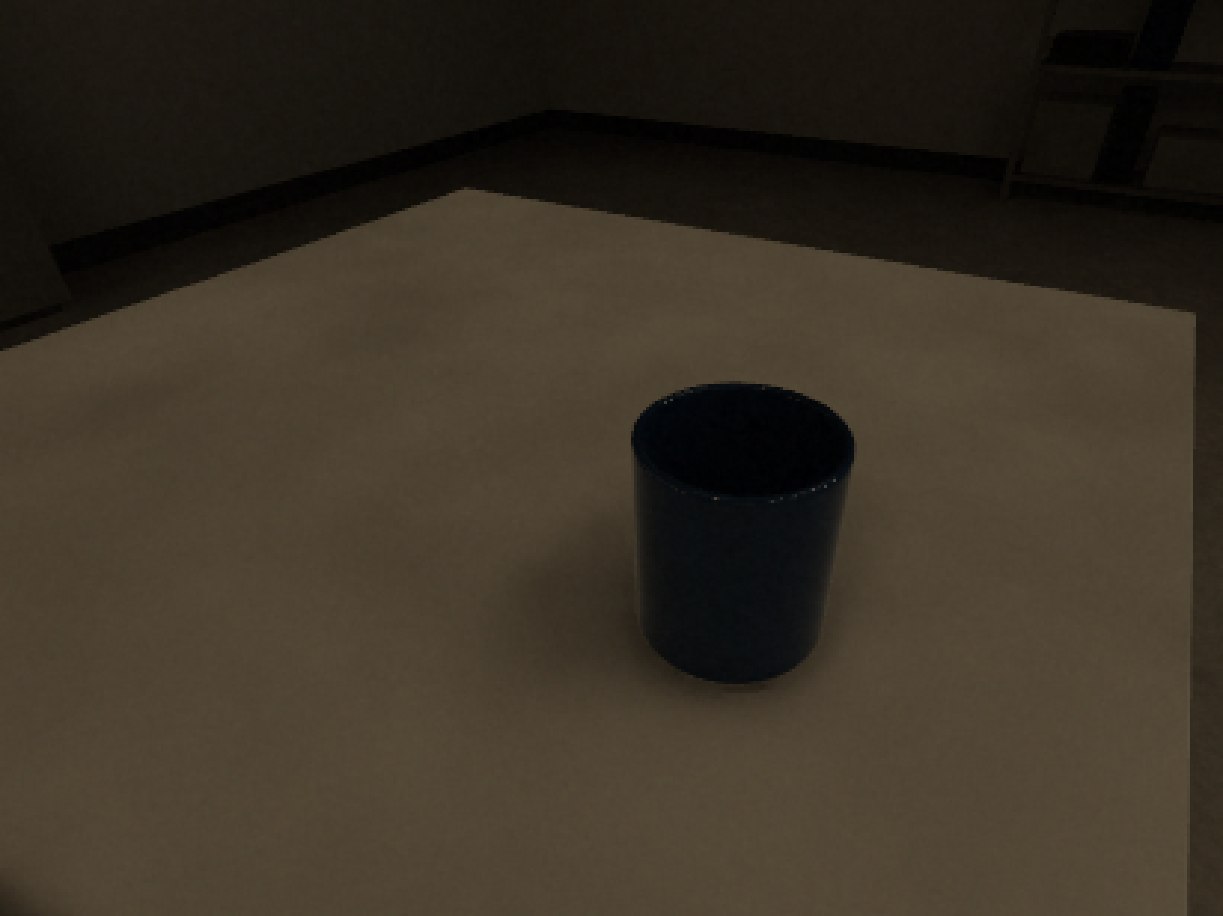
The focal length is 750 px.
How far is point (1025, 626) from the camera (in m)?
0.322
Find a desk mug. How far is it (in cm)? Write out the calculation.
Location: (733, 447)
Endpoints: (743, 383), (743, 684)
Size in pixels = 684 − 383 = 301 px
Actual size ≈ 11.8 cm
Distance = focal length × actual size / size in pixels = 750 × 11.8 / 301 = 29.4 cm
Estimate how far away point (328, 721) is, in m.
0.285
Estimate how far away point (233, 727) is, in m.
0.283
